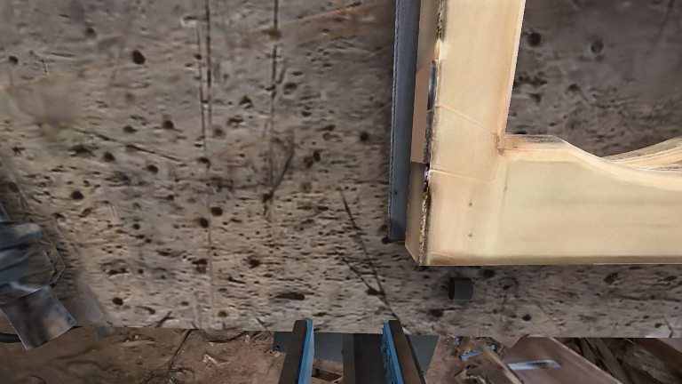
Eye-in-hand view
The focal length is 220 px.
**Estimate the true distance between the spot at pixel (404, 360) and the small dark cylinder near (464, 290).**
12.5 centimeters

**depth of the small dark cylinder near (464, 290)**
18.3 centimeters

**How far is the spot at pixel (111, 317) from where the picture was taken?**
20.5 centimeters

**Let me know the depth of the spot at pixel (555, 170).**
11.3 centimeters

**What's the spatial distance between the spot at pixel (135, 63) and the spot at pixel (555, 170)?**
28.2 centimeters

**How far does the camera sit from the spot at pixel (135, 63)?**
16.0 centimeters

**Estimate the distance between the camera and the spot at pixel (16, 21).**
15.6 centimeters

